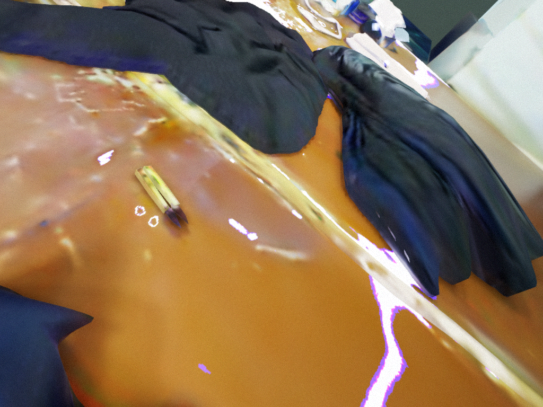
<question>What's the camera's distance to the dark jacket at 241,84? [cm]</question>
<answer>Looks like 69.3 cm.</answer>
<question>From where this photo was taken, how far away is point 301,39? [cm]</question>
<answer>The camera is 102.8 cm from point 301,39.</answer>
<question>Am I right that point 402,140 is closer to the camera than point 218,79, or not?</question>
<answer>no</answer>
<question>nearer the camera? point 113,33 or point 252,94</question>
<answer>point 113,33</answer>
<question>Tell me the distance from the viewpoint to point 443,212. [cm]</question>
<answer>Around 72.2 cm.</answer>
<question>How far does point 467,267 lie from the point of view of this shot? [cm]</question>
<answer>It's roughly 72.5 cm from the lens.</answer>
